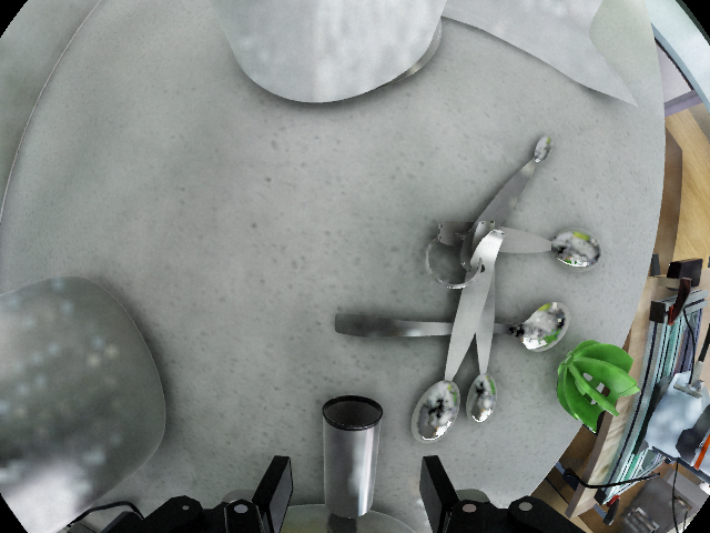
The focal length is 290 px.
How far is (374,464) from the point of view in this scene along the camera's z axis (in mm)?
141

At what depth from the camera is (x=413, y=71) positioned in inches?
5.72

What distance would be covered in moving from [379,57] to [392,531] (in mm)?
288

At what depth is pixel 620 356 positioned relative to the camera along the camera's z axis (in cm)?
12.7

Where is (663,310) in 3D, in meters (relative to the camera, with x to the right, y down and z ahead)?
(0.564, 0.080, 0.310)

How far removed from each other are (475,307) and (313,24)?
156mm

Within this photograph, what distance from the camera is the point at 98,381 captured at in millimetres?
101

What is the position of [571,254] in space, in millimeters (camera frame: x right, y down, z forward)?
(139, -7, 150)

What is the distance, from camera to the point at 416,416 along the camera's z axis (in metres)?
0.157

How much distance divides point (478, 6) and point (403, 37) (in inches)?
4.82

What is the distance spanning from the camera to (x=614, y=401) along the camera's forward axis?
0.398 ft

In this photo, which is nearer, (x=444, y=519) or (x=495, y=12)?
(x=444, y=519)

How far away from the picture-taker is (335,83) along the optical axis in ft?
0.419

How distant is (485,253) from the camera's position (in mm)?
144

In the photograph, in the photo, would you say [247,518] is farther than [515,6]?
No

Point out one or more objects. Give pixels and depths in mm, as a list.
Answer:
- metal spoon [535, 338]: 147 mm

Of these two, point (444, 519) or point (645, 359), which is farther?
point (645, 359)

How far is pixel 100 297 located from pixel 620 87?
418 millimetres
